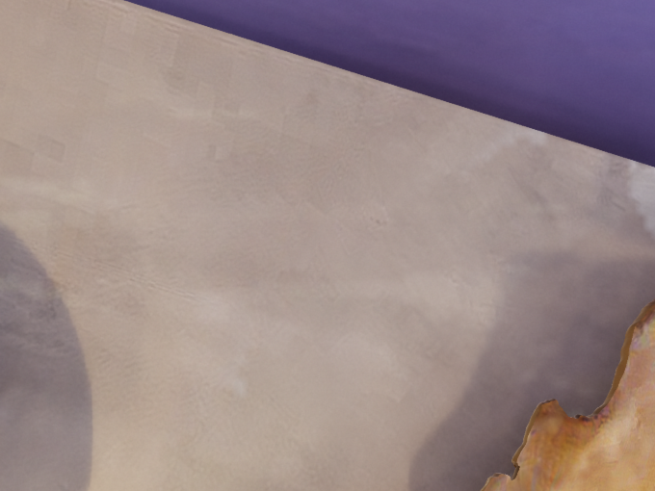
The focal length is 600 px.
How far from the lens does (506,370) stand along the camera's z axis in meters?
0.209

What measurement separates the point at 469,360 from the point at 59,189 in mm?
158

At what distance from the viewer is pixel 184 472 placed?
186 mm

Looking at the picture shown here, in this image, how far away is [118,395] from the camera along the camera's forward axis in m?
0.192

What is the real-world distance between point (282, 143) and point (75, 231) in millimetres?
82

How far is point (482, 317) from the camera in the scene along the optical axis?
0.214 metres

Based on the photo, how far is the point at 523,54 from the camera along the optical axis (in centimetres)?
24.1

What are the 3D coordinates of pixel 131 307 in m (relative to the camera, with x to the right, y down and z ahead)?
(-0.068, 0.022, 0.202)

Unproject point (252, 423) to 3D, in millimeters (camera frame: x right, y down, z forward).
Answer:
(-25, 60, 194)

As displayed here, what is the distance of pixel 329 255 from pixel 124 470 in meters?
0.100

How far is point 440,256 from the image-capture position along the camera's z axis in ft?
0.723

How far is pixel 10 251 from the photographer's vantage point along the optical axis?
0.204 meters

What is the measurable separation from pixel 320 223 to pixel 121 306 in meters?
0.076

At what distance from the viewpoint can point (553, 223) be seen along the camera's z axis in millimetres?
229

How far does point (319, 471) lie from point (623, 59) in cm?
18.4

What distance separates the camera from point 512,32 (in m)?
0.232

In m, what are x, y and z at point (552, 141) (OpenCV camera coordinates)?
(0.087, -0.039, 0.241)
